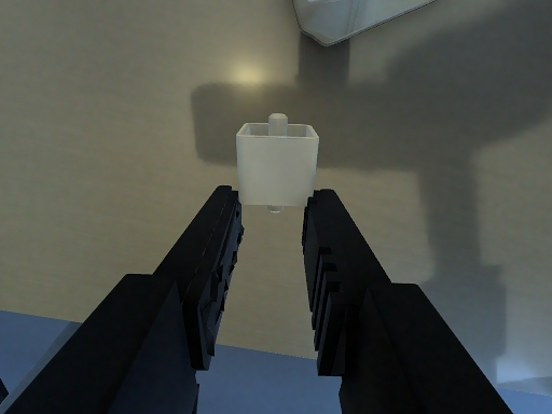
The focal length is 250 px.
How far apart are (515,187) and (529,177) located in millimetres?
10

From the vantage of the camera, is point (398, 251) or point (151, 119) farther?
point (398, 251)

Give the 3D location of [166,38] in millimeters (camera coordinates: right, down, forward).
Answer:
(-64, -99, 147)

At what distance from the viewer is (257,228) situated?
0.207m

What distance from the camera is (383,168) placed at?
182 millimetres

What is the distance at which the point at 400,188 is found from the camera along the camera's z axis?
18.9 centimetres

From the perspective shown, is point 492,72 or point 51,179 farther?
point 51,179

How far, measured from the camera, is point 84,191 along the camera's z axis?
19.3 centimetres

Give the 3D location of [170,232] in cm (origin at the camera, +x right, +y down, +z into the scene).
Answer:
(-8.8, 2.1, 21.0)

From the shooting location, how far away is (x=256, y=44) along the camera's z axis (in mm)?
148

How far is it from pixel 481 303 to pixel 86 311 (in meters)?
0.392

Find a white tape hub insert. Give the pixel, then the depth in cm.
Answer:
(291, 168), 5.7 cm

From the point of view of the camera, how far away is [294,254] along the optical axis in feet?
0.719

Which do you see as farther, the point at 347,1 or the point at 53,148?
the point at 53,148

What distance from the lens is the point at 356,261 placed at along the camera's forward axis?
0.040 m

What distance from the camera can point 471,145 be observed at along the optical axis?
0.173 m

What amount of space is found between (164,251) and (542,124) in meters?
0.294

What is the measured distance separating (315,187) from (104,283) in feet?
0.709
